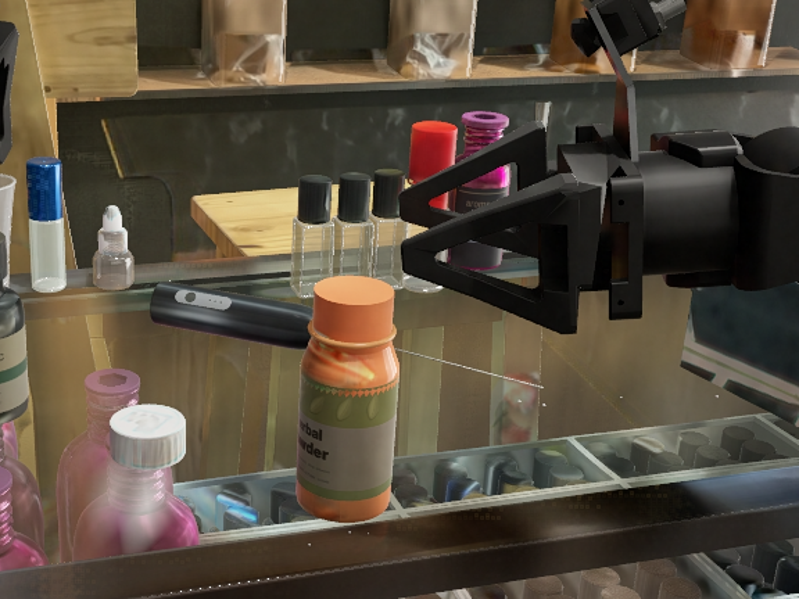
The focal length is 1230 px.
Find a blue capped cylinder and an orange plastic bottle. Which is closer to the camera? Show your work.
Blue capped cylinder: pixel (46, 275), depth ≈ 88.6 cm
Orange plastic bottle: pixel (350, 365), depth ≈ 58.5 cm
Depths: 58.5 < 88.6
Closer to the camera: orange plastic bottle
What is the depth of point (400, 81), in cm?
180.0
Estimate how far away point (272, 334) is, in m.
0.800
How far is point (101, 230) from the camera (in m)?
0.893
